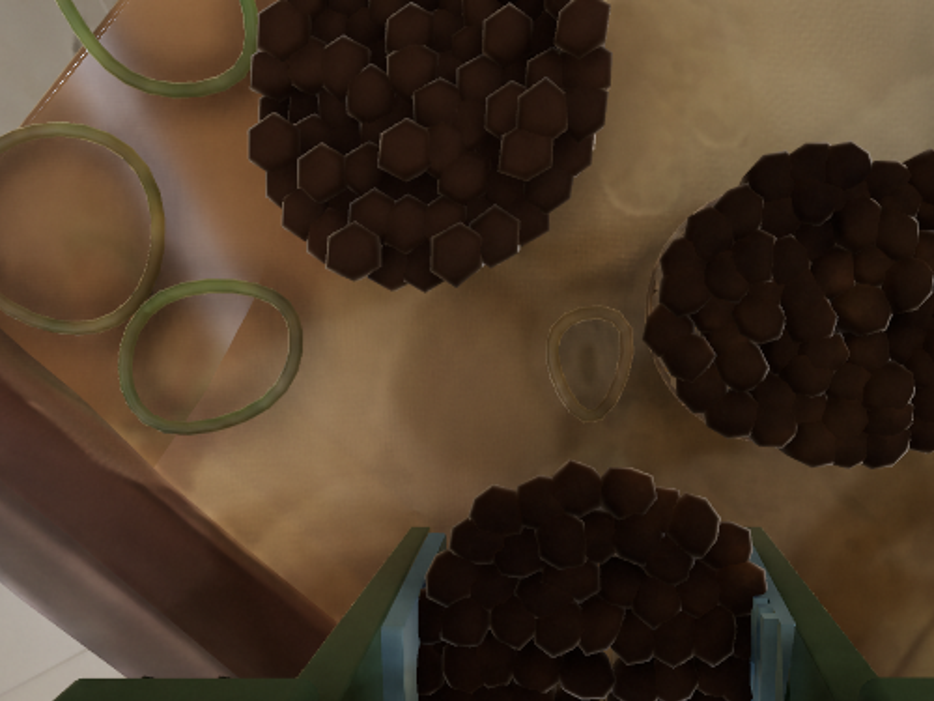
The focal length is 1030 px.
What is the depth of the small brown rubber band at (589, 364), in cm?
21.3
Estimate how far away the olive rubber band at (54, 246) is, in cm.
20.0
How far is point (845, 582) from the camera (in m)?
0.224
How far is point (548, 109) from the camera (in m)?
0.142
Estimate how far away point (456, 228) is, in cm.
14.7
